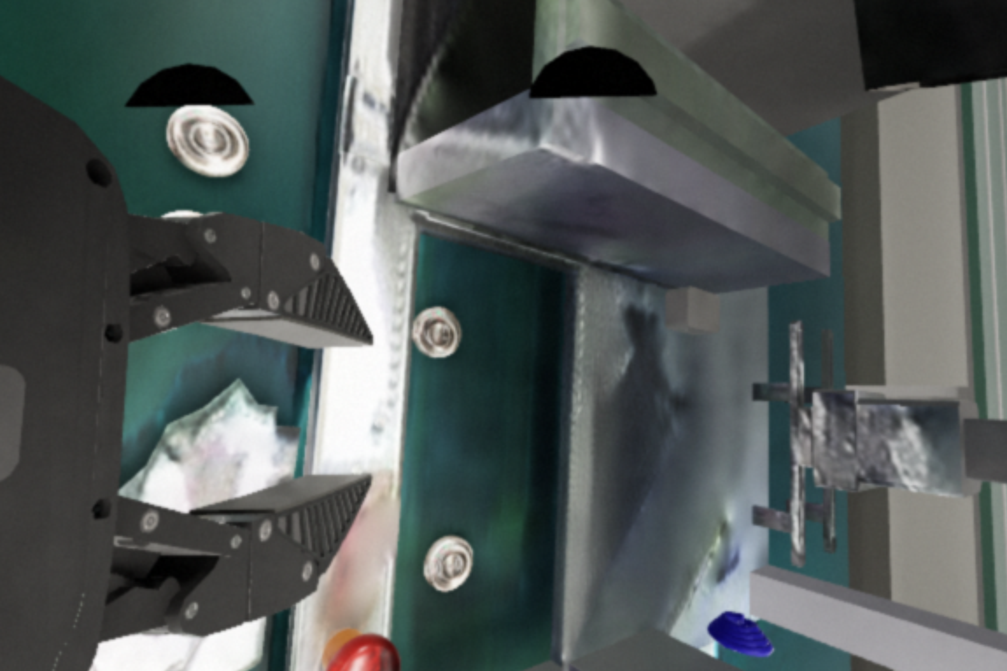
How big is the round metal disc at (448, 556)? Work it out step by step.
Actual span ≈ 3.6 cm
Edge pixels: (448, 536), (448, 589)
Span in pixels = 589 − 536 = 53 px
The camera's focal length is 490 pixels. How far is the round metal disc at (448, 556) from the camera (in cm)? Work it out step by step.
Distance = focal length × actual span ÷ span in pixels = 490 × 3.6 ÷ 53 = 33.3 cm
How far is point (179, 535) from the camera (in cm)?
9.8
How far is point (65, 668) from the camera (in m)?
0.061
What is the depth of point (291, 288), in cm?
14.3
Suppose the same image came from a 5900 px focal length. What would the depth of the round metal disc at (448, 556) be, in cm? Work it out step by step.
Distance = focal length × actual span ÷ span in pixels = 5900 × 3.6 ÷ 53 = 400.8 cm
